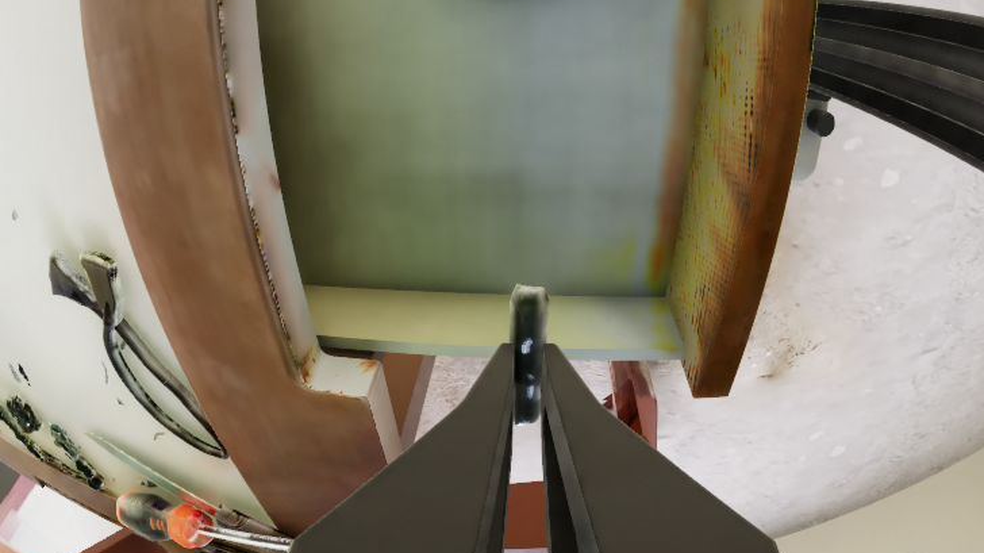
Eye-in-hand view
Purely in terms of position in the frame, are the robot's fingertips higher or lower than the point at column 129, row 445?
The robot's fingertips are higher in the frame.

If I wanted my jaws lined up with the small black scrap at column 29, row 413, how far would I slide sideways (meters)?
From here, 0.389 m left.

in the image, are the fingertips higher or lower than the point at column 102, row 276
The fingertips are lower in the image.

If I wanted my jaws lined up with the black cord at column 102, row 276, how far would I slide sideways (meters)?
From here, 0.175 m left.

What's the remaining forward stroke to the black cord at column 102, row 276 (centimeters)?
3.4 cm in the pointing direction.

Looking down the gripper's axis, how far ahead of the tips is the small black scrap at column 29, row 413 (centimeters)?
4.0 cm more.

